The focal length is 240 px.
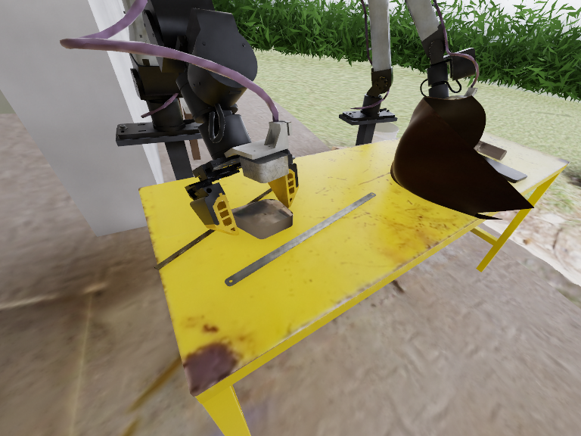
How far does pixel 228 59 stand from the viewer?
24.5cm

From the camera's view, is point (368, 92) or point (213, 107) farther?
point (368, 92)

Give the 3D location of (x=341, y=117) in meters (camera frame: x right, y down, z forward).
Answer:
(0.180, -0.349, 0.822)

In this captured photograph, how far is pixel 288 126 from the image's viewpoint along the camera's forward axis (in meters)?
0.279

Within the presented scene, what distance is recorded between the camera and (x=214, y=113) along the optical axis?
0.315 meters

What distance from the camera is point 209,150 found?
332 mm

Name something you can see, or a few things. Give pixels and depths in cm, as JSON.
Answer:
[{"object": "grey block", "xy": [274, 215], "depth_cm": 35.6}, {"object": "thin dark metal rod", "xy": [197, 240], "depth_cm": 34.2}, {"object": "flat grey blade", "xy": [244, 274], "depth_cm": 29.9}]

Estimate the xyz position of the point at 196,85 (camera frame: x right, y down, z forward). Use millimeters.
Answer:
(-96, -138, 272)

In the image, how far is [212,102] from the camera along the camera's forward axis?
0.940 ft

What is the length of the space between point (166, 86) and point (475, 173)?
0.599 metres

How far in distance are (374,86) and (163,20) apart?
2.122ft

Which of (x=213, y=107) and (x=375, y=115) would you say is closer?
(x=213, y=107)

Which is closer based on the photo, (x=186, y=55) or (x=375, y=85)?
(x=186, y=55)

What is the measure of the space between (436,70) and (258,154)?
2.343ft

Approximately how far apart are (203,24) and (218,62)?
32 millimetres

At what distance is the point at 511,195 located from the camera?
30.6 cm

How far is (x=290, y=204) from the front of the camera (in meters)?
0.388

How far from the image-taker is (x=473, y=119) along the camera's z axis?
45.1 cm
